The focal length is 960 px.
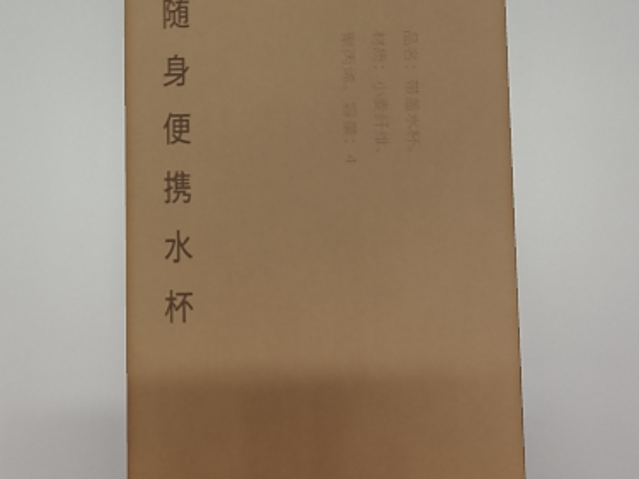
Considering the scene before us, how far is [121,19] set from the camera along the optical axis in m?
0.221

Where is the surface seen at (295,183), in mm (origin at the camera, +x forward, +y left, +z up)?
(155, 4, 9)

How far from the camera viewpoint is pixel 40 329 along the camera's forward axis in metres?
0.215

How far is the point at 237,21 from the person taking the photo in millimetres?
157

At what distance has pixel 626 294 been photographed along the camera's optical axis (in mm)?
219

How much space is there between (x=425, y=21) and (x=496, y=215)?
0.034m

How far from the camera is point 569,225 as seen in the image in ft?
0.723

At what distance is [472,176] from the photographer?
0.156 meters

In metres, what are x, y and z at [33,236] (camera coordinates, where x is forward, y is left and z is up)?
(0.216, 0.065, 0.001)

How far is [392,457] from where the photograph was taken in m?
0.152

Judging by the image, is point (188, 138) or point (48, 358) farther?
point (48, 358)

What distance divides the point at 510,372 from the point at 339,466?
3.1cm

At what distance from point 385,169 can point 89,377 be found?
9.5cm

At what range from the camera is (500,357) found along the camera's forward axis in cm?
15.4

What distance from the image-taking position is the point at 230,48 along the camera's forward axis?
15.6 centimetres

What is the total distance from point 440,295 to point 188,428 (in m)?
0.045

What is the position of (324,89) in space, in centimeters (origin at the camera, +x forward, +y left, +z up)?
(15.6, -0.1, 2.4)

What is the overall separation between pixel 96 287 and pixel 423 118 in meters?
0.095

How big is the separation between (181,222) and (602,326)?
109mm

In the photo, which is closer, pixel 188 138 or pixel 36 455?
pixel 188 138
